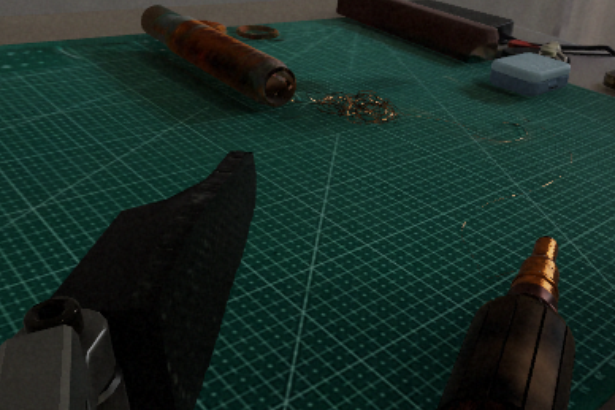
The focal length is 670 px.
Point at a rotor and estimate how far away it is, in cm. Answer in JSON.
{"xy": [508, 330], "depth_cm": 18.9}
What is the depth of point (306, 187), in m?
0.33
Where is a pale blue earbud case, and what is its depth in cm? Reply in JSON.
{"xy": [522, 72], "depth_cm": 50.5}
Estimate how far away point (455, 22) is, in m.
0.60
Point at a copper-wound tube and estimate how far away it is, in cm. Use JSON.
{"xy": [262, 75], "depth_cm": 41.0}
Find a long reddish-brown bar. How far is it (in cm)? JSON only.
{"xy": [460, 37], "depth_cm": 58.3}
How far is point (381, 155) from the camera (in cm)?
37.1
